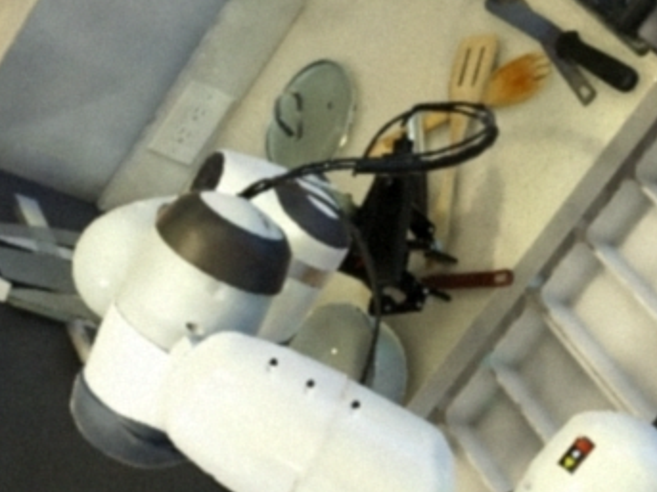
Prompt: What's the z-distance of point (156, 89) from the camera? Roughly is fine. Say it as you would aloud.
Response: seven feet

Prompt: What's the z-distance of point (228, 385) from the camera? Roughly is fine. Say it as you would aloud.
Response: three feet

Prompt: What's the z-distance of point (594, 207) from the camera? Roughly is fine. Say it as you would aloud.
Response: six feet

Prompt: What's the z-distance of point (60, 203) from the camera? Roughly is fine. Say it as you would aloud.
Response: seven feet

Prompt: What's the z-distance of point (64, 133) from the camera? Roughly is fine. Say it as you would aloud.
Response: seven feet

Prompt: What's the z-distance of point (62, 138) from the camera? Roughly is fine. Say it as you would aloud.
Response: seven feet

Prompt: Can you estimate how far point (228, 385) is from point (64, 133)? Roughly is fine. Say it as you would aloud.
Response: four feet

